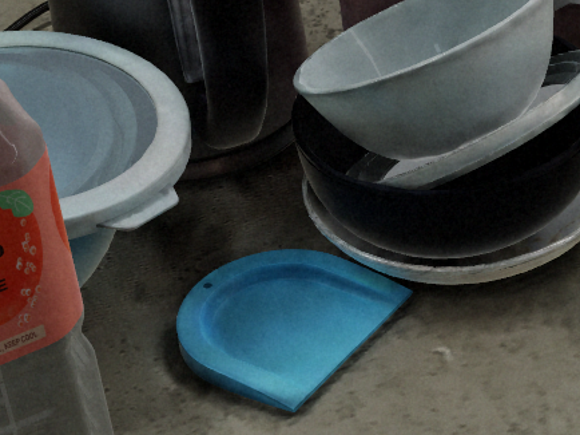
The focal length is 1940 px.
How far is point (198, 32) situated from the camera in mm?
1016

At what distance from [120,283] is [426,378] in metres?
0.193

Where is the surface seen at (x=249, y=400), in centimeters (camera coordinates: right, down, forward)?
(-2.1, 9.3, 98.6)

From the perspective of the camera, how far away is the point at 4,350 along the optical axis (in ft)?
2.618

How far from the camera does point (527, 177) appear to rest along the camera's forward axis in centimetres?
98.2

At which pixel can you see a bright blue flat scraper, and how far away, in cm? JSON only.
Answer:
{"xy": [277, 312], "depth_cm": 103.2}

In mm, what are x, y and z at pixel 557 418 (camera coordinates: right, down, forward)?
(131, 98, 949)

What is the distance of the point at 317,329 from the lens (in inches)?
40.02

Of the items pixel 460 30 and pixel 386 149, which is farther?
pixel 460 30

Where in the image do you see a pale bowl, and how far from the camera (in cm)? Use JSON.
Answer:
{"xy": [455, 39], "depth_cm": 109.6}

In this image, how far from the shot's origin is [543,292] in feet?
3.371

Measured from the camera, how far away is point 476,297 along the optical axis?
40.57 inches

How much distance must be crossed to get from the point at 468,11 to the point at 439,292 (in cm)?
16.6

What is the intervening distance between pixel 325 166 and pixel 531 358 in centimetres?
14.5

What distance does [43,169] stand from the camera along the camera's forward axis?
0.773 metres

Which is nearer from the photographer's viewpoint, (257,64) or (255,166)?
(257,64)

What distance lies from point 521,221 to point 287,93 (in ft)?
0.669

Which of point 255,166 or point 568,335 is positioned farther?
point 255,166

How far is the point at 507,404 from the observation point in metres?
0.961
